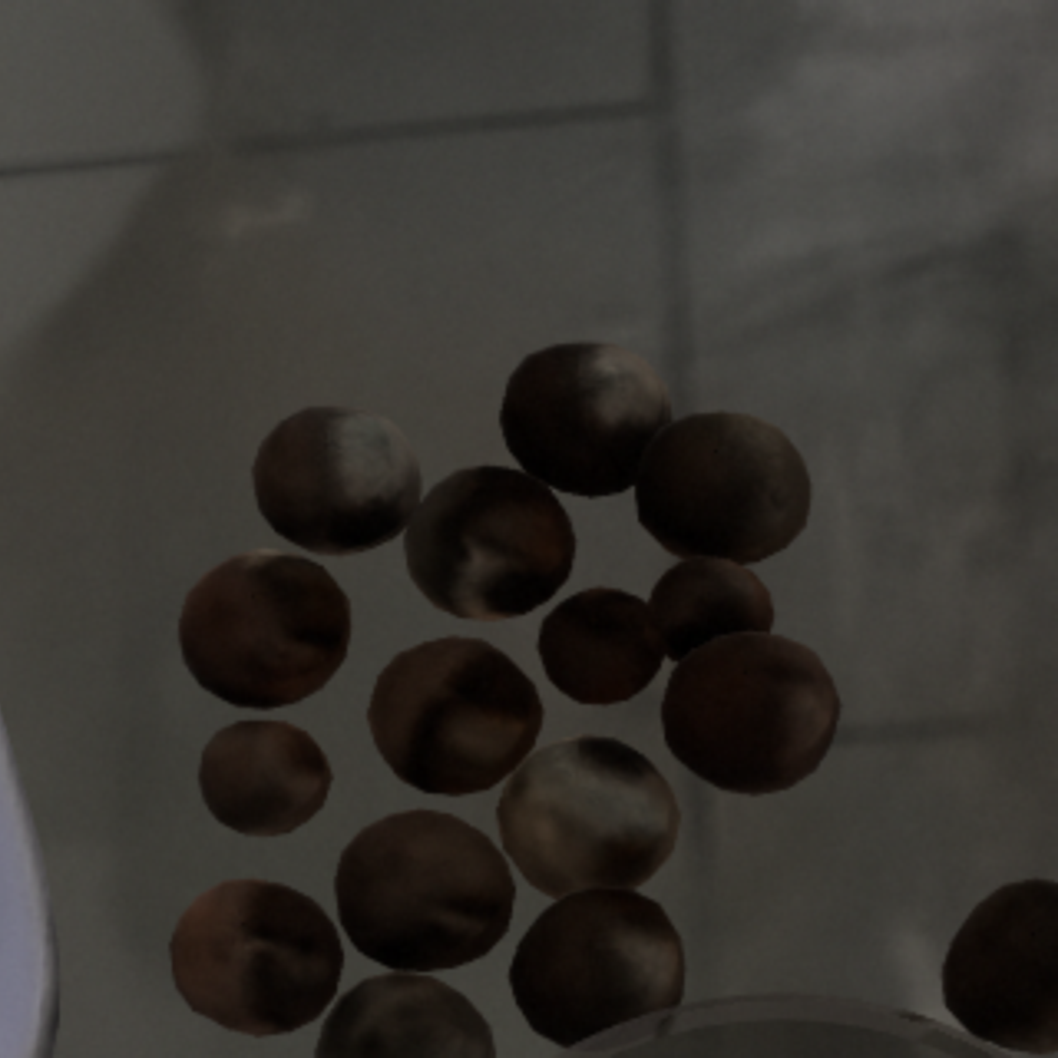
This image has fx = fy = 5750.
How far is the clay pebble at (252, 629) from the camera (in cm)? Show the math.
Physical size: about 2.3 cm
Endpoints: (178, 629), (349, 629)
Size in pixels = 349 - 178 = 171 px
Distance from the camera = focal length * physical size / size in pixels = 5750 * 2.3 / 171 = 77.3 cm
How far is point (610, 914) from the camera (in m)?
0.740
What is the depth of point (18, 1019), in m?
0.760
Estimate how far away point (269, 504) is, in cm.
78.3
